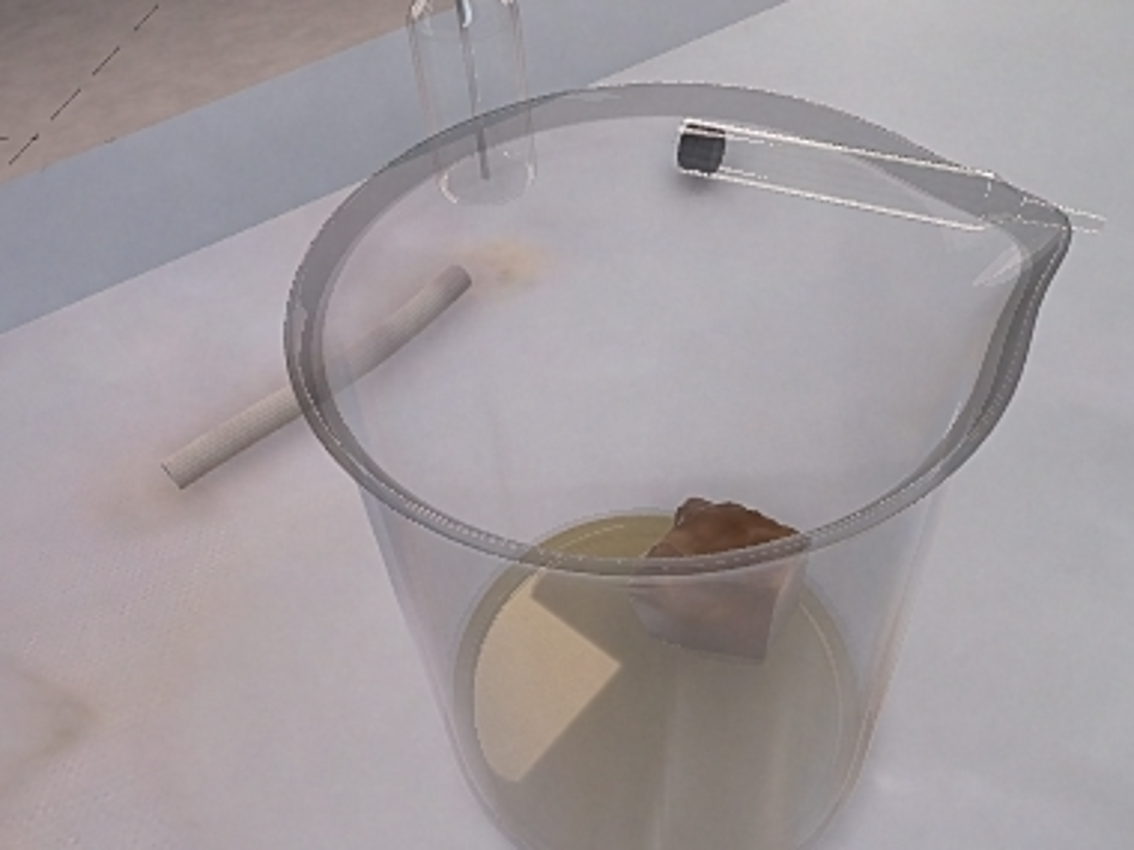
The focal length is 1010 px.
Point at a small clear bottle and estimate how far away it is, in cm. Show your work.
Pixel: (470, 73)
Endpoints: (409, 30), (518, 10)
Size in the image = sqrt((518 - 409)^2 + (30 - 10)^2) = 111 px
Real size: about 2.7 cm
Depth = focal length * real size / size in the image = 1010 * 2.7 / 111 = 24.6 cm
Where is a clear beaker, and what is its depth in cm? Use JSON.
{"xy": [783, 356], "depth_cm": 15.2}
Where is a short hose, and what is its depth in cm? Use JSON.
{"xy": [222, 448], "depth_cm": 22.0}
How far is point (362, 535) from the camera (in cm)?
20.5
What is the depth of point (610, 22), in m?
0.359
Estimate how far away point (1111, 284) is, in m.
0.230
